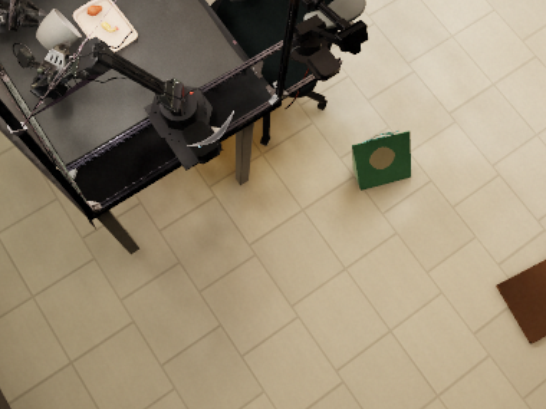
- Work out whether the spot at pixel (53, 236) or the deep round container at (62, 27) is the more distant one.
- The farther one is the spot at pixel (53, 236).
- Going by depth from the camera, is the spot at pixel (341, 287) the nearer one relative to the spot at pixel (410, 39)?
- yes
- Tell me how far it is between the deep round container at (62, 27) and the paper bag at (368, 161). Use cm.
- The distance is about 138 cm.
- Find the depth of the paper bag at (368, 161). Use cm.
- Close to 247 cm.
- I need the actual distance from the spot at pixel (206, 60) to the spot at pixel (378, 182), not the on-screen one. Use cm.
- Around 111 cm, point to point.
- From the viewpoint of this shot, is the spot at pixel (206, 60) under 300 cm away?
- yes
